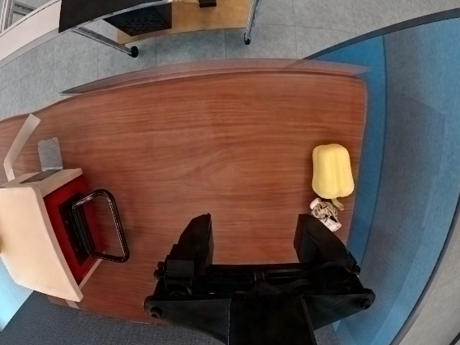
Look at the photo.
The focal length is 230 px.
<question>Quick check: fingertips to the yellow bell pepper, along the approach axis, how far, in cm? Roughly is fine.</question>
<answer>9 centimeters</answer>
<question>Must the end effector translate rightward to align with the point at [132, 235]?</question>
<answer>No</answer>
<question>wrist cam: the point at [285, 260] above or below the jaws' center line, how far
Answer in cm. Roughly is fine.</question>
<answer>13 centimeters down</answer>
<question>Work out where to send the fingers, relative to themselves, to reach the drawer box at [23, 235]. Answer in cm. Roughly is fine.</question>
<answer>25 centimeters left, 4 centimeters down, 2 centimeters forward</answer>
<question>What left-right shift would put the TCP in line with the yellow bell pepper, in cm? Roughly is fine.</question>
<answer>9 centimeters right</answer>
